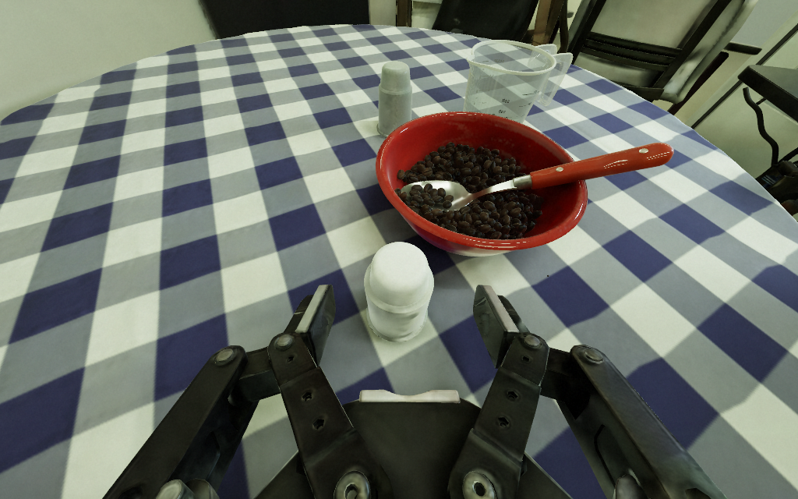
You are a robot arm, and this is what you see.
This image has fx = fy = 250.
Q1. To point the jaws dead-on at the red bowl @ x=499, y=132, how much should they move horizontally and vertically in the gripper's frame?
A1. Right 9.5 cm and up 8.1 cm

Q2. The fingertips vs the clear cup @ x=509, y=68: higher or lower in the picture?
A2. Lower

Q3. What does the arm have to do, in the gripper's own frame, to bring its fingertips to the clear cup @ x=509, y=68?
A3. Right 12.5 cm, up 14.6 cm and forward 22.7 cm

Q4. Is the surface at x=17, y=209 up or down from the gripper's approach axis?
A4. Up

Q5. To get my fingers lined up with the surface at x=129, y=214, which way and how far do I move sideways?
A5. Left 25.2 cm

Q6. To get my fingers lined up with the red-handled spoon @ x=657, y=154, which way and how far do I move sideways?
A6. Right 17.1 cm

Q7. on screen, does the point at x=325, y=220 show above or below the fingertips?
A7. Above

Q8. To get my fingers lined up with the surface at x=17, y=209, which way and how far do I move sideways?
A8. Left 35.5 cm

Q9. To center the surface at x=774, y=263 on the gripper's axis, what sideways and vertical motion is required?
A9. Right 32.9 cm and down 2.3 cm

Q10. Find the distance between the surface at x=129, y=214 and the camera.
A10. Approximately 23.0 cm

